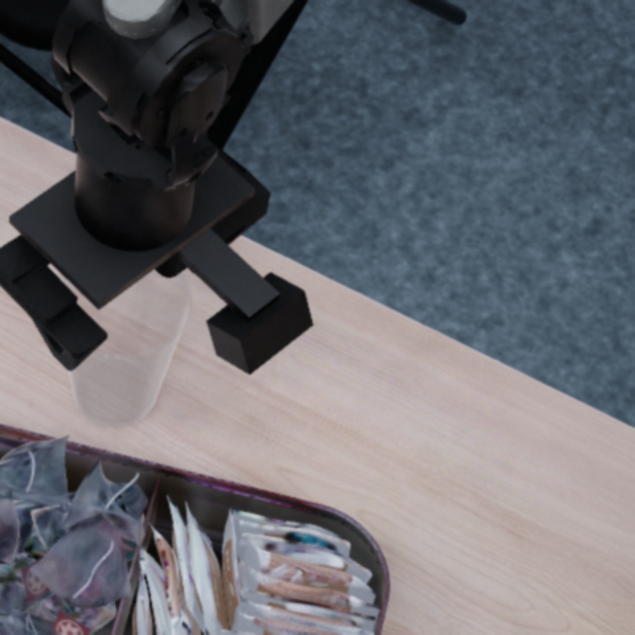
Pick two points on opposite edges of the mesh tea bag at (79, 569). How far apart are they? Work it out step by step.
True size ≈ 4.1 cm
Edge pixels: (66, 532), (93, 608)
Size in the image = √((93 - 66)² + (608 - 532)²) = 81 px
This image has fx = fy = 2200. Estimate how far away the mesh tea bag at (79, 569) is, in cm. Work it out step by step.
Depth = focal length · true size / size in the image = 2200 · 4.1 / 81 = 111.4 cm
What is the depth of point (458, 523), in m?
1.189
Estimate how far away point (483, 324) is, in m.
1.989
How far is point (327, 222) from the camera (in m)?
2.037
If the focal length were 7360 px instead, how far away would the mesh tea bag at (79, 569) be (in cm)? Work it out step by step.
Depth = focal length · true size / size in the image = 7360 · 4.1 / 81 = 372.5 cm
